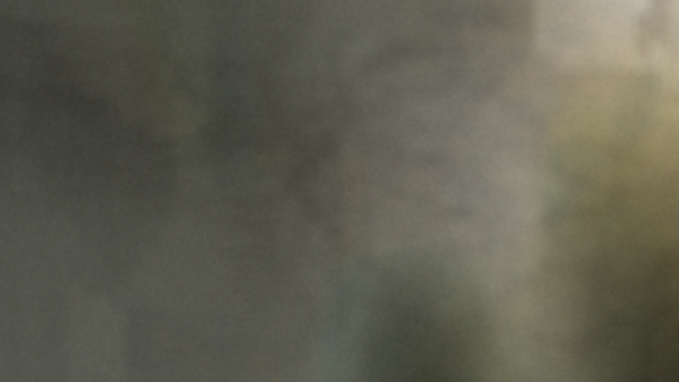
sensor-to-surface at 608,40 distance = 13.1 centimetres
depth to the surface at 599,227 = 13.7 centimetres
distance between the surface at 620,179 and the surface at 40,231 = 7.6 centimetres
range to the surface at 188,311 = 16.0 centimetres
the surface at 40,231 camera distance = 16.6 centimetres
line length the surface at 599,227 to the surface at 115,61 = 6.1 centimetres
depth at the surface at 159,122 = 15.4 centimetres
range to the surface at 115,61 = 15.4 centimetres
